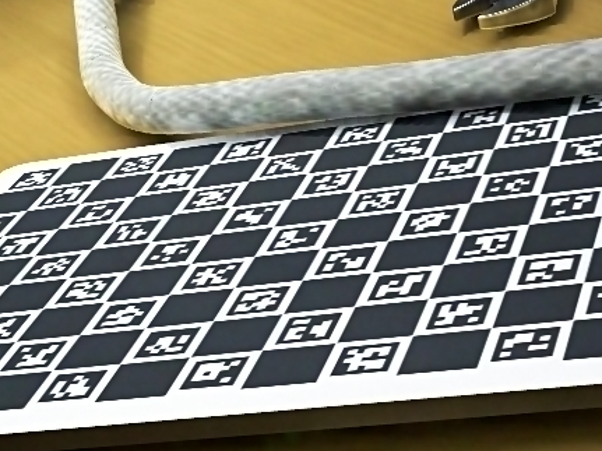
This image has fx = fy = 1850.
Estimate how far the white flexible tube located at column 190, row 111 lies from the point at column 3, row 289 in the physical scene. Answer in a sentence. My estimate is 112 mm.
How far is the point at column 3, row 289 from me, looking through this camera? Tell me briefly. Roughly 555 mm from the viewpoint.
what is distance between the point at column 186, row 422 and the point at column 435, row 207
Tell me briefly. Roughly 119 mm in a straight line.
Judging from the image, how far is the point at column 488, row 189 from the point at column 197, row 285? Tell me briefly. Best guess: 88 mm.
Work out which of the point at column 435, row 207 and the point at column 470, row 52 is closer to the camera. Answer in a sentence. I'd say the point at column 435, row 207.
